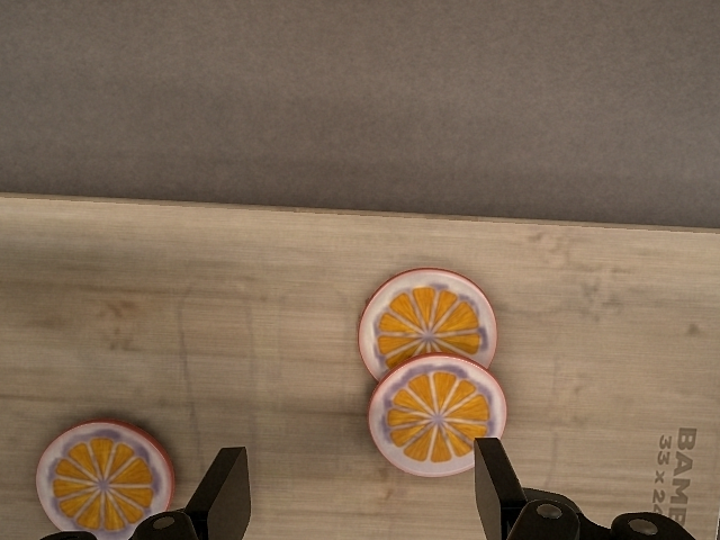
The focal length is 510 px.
1. The surface at column 640, row 532 nearer to the lens than the orange slice at column 434, row 393?
yes
2. Length of the straight line joining the orange slice at column 434, row 393 and the surface at column 640, row 532? I need it in inches. Number only.
4.2
3. I'd like the distance from the camera to the surface at column 209, row 65. I need it in inches. Number only.
8.5
